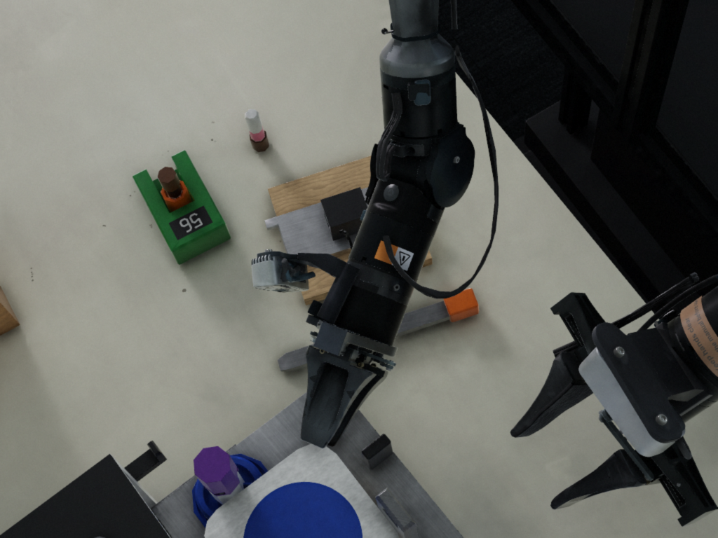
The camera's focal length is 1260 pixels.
| the green block seen at (198, 221) camera distance (inches) | 45.3 |
| camera distance difference the point at (505, 72) vs the point at (218, 41) (inches) | 32.8 |
| the point at (317, 278) camera range (inches) | 44.8 |
| estimated depth of the vial seen at (168, 181) (inches) | 44.3 |
| the point at (172, 511) camera range (inches) | 40.0 |
| the purple octagonal cylinder seen at (206, 464) observed depth (inches) | 36.8 |
